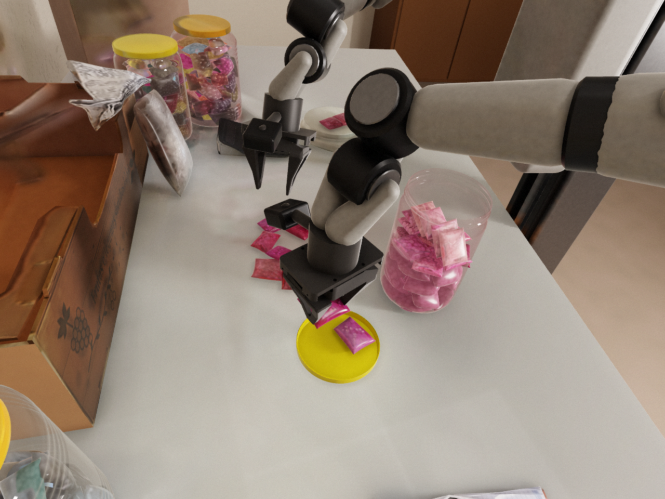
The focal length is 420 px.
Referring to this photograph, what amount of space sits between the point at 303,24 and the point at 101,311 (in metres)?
0.449

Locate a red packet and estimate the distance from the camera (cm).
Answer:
(268,243), 69.9 cm

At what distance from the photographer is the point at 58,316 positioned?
408 millimetres

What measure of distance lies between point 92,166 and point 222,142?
250mm

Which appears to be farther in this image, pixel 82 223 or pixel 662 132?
pixel 82 223

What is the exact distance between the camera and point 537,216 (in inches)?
31.13

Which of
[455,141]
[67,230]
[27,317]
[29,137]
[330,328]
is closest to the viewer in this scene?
[455,141]

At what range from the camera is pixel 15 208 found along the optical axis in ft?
2.321

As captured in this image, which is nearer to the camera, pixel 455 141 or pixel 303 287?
pixel 455 141

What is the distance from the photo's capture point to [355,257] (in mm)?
446

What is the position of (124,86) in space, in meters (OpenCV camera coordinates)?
(-0.335, -0.262, 0.683)

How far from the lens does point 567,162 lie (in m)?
0.294

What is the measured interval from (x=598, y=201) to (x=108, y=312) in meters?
0.827

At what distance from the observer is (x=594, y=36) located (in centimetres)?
51.9

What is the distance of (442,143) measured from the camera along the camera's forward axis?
0.342 metres

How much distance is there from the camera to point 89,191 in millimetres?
758

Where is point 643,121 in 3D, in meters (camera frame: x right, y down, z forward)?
(0.186, -0.077, 0.253)

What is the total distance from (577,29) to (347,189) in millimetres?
384

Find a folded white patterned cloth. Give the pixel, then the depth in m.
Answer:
(98,81), 0.694 m
